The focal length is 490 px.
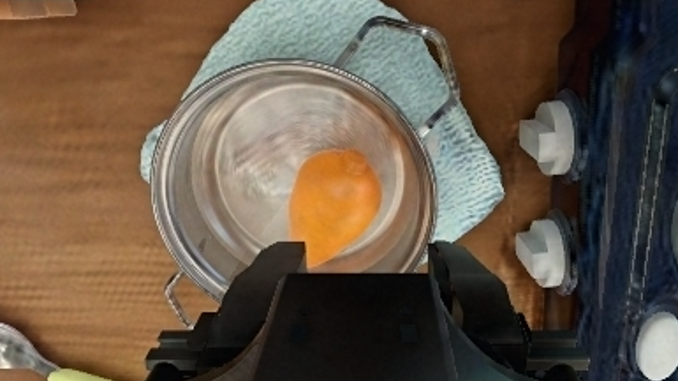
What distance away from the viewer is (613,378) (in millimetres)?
186

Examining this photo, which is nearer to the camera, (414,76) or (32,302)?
(414,76)

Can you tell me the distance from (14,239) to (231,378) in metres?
0.189

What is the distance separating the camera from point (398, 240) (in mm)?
200

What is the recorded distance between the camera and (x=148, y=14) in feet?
0.630

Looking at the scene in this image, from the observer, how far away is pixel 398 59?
184 mm

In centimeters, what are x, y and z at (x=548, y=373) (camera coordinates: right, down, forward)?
(4.8, 4.2, 10.9)

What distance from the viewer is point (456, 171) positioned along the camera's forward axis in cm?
19.8

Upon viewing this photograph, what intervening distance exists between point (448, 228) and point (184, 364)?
12.5 centimetres

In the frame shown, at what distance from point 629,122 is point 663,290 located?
64 mm

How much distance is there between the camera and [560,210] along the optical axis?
19.1cm

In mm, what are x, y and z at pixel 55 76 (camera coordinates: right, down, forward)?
(-112, -45, 204)

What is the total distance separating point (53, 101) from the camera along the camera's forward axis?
20.8 centimetres

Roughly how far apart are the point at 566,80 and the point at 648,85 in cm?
3.4

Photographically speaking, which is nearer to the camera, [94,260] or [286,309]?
[286,309]

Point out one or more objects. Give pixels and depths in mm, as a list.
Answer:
- white stove button (655, 336): 170 mm
- stove knob (534, 246): 191 mm

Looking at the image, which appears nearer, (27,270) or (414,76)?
(414,76)

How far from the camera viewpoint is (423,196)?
0.172 metres
